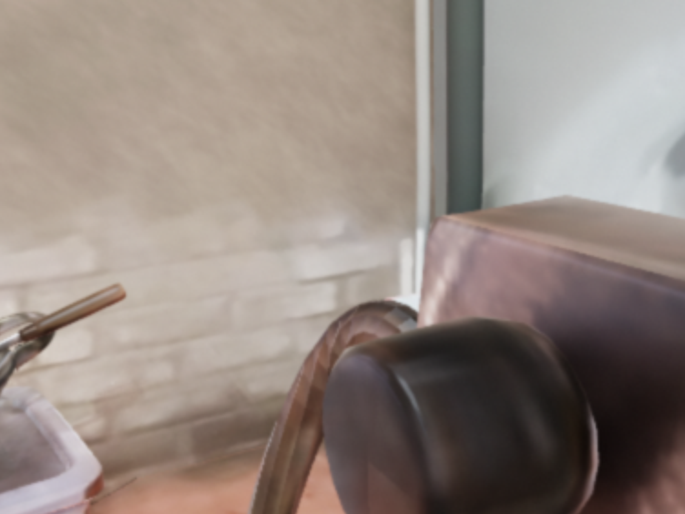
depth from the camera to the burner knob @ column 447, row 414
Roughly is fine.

about 0.12m

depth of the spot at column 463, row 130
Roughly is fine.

about 1.43m

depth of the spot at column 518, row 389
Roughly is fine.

about 0.12m

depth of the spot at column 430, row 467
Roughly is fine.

about 0.11m

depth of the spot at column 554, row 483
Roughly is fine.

about 0.12m

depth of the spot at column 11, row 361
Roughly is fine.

about 0.90m

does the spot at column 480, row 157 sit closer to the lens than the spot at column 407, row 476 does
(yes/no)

no

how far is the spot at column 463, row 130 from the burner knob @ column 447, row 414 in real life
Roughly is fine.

about 1.34m

